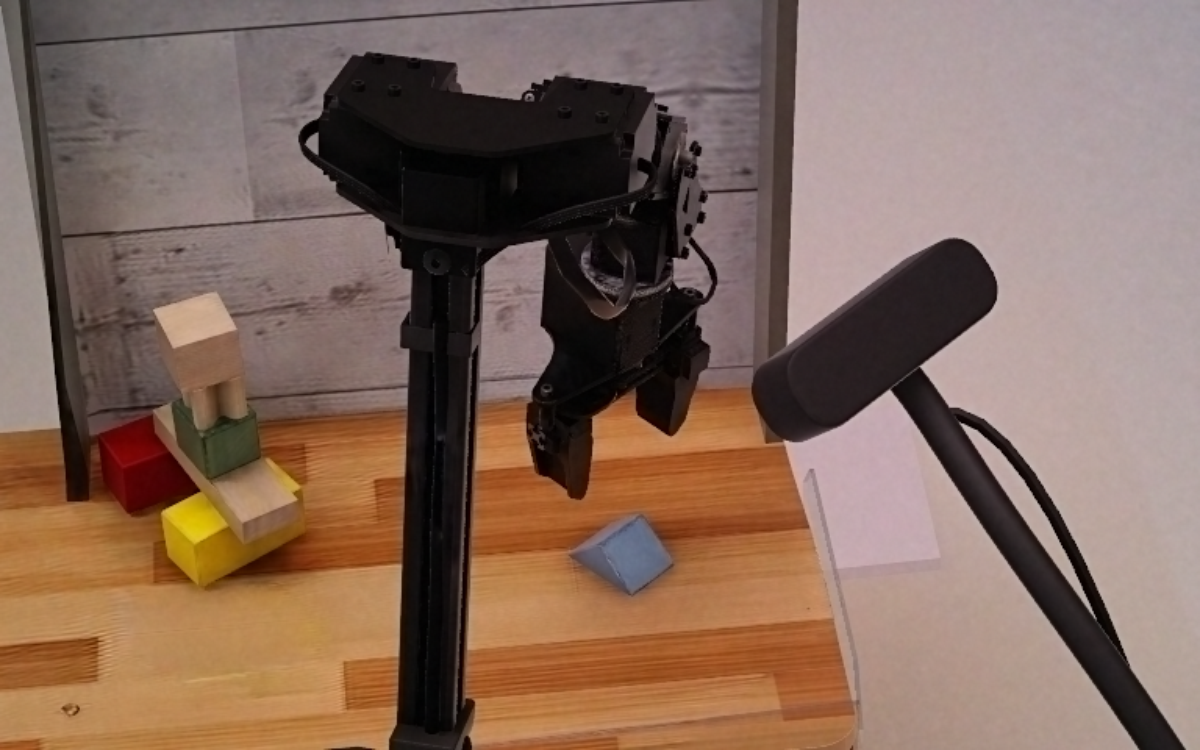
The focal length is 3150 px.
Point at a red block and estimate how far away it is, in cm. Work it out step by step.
Position in the image: (133, 485)
Opposite edges: (127, 423), (158, 503)
Apparent size = sqrt((158 - 127)**2 + (503 - 423)**2) = 86 px
Physical size ~ 4.0 cm
Depth = focal length * physical size / apparent size = 3150 * 4.0 / 86 = 146.5 cm
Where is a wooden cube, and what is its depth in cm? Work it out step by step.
Position in the image: (207, 350)
Opposite edges: (187, 300), (211, 384)
Apparent size = sqrt((211 - 187)**2 + (384 - 300)**2) = 87 px
Physical size ~ 3.9 cm
Depth = focal length * physical size / apparent size = 3150 * 3.9 / 87 = 141.2 cm
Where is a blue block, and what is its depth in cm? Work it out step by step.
Position in the image: (621, 563)
Opposite edges: (598, 576), (656, 534)
Apparent size = sqrt((656 - 598)**2 + (576 - 534)**2) = 72 px
Physical size ~ 3.2 cm
Depth = focal length * physical size / apparent size = 3150 * 3.2 / 72 = 140.0 cm
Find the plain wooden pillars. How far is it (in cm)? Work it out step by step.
Position in the image: (233, 397)
Opposite edges: (192, 412), (245, 396)
Apparent size = sqrt((245 - 192)**2 + (412 - 396)**2) = 55 px
Physical size ~ 2.5 cm
Depth = focal length * physical size / apparent size = 3150 * 2.5 / 55 = 143.2 cm
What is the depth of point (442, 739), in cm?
107.3
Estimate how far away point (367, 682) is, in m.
1.39
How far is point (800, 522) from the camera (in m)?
1.46
